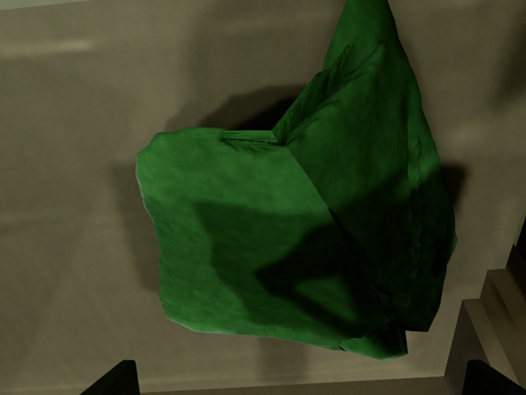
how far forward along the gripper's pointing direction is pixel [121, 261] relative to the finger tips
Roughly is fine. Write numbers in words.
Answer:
Three inches
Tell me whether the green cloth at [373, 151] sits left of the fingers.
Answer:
No
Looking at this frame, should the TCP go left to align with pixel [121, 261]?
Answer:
Yes
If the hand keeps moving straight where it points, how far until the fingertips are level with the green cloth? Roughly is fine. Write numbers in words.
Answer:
One inch
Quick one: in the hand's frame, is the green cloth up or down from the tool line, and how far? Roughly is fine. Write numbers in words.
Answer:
Two inches up
